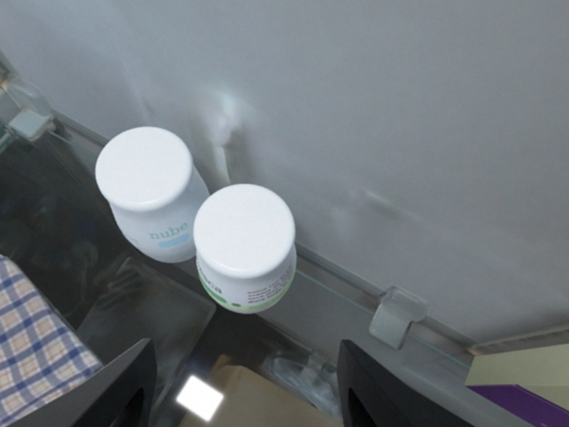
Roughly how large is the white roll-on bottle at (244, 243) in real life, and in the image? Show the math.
Physical size ~ 6.6 cm
Opposite edges: (242, 184), (247, 311)
Size in pixels = sqrt((247 - 242)**2 + (311 - 184)**2) = 127 px
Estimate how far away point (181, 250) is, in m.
0.214
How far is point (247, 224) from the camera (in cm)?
16.7
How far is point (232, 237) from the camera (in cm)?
16.5
